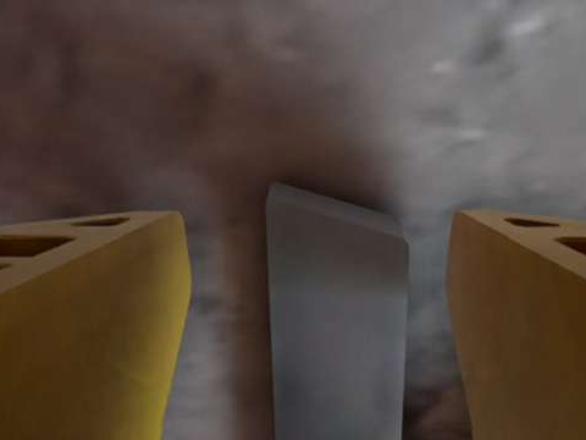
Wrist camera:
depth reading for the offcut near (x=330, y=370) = 9.0 cm
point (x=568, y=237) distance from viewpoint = 5.7 cm
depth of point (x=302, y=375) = 9.1 cm
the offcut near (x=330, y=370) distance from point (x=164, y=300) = 3.1 cm
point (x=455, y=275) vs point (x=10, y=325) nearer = Point (x=10, y=325)
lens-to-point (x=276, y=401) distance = 9.3 cm
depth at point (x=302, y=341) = 8.9 cm
